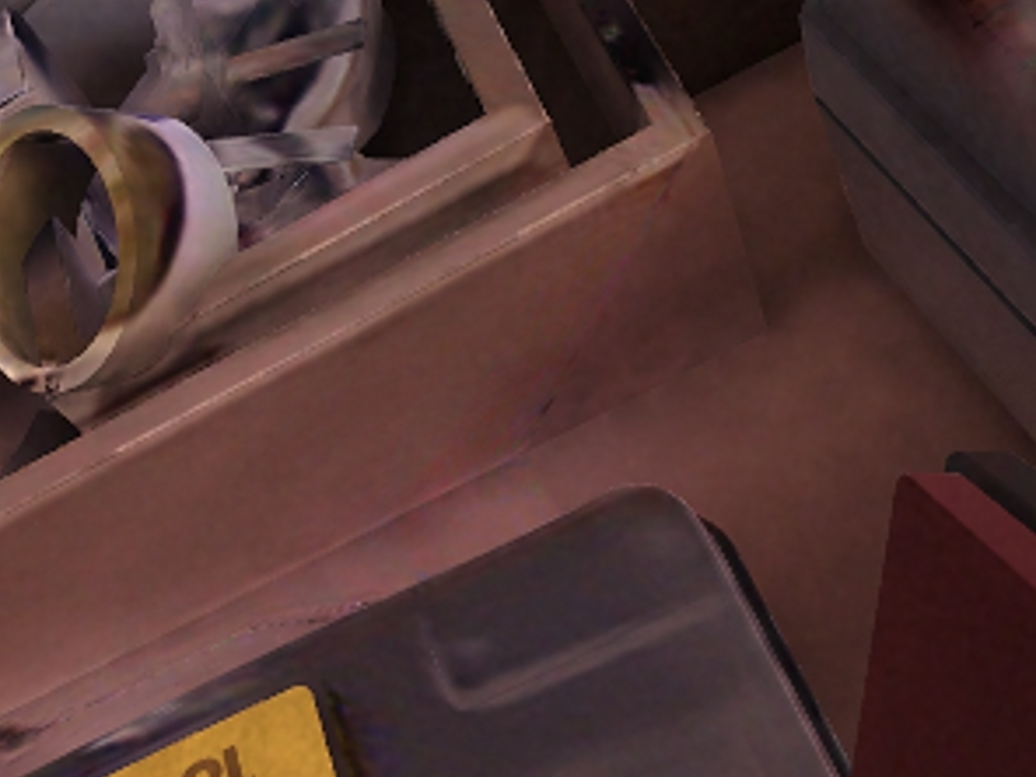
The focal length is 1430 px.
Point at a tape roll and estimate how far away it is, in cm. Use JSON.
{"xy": [152, 278], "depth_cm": 44.2}
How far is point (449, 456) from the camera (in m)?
0.517
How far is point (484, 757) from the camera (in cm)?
36.6
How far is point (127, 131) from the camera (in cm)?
45.0
